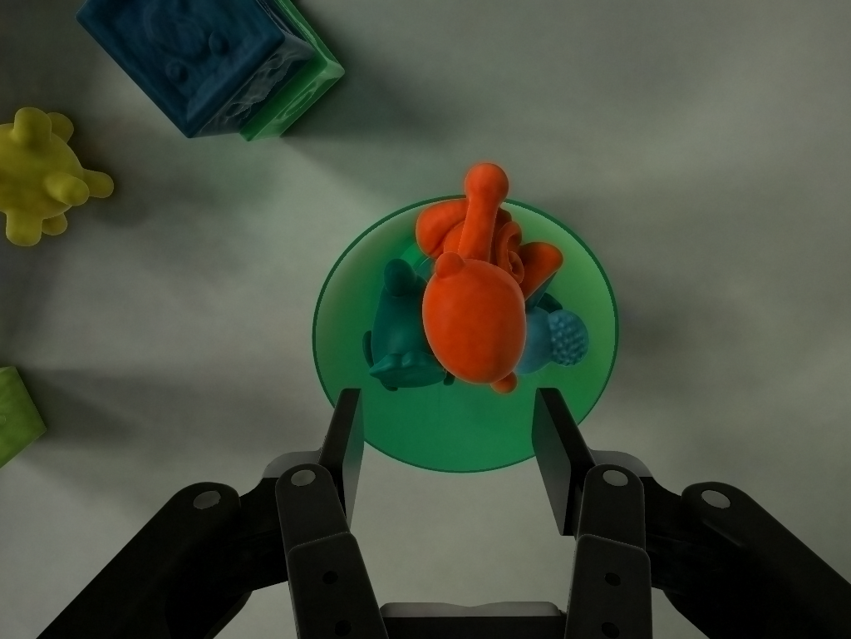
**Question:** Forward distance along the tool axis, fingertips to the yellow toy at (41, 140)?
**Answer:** 13.7 cm

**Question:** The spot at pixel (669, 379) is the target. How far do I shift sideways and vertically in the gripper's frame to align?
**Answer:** right 16.1 cm, then down 8.7 cm

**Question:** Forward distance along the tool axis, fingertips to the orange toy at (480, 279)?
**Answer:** 3.9 cm

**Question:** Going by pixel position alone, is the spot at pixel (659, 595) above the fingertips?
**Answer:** no

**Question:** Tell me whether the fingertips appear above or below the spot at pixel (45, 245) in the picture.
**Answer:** below

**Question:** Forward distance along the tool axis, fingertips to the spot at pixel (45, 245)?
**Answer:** 18.0 cm

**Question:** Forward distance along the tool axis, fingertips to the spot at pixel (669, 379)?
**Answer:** 17.5 cm

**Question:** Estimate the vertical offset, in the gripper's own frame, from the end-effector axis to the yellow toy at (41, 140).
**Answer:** up 7.1 cm

